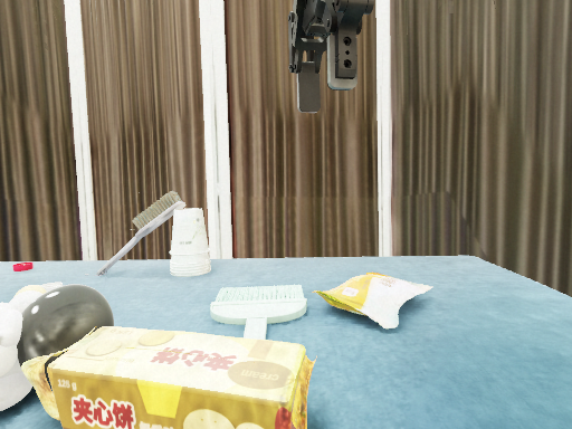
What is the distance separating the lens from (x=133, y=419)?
0.640ft

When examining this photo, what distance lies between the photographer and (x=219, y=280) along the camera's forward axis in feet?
1.79

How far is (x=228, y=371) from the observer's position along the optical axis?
0.19 m

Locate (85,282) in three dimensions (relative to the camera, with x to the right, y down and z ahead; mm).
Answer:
(-343, 116, 567)

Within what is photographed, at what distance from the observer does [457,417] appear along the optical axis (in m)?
0.21

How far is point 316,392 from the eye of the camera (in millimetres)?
242

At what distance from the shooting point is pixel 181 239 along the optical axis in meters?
0.58

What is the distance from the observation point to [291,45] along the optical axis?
13.54 inches

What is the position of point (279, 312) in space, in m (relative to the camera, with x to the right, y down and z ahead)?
(-0.007, 0.112, 0.378)

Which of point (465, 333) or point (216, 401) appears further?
point (465, 333)

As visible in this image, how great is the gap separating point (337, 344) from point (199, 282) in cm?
29.9

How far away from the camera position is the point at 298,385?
19.1 centimetres

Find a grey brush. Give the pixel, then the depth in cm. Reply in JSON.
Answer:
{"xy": [154, 211], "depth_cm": 60.3}

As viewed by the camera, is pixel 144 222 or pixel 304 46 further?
pixel 144 222

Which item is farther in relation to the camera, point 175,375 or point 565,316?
point 565,316

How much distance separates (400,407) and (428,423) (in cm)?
2.0

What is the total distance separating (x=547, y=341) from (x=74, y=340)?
40.5 cm

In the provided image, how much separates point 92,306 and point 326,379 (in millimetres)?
197
